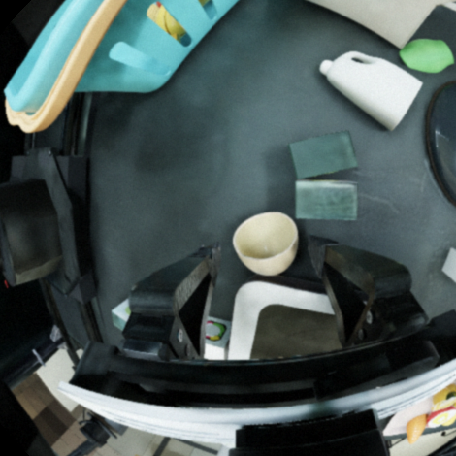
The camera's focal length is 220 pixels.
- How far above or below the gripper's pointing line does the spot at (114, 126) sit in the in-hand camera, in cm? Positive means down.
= -8.4
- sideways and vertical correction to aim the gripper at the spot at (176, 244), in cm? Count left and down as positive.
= +7.8, +2.8
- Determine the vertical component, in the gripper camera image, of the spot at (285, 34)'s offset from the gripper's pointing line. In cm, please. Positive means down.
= -15.4
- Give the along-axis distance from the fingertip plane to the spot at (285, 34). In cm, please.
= 6.6
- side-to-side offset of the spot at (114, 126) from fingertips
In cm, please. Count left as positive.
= +15.0
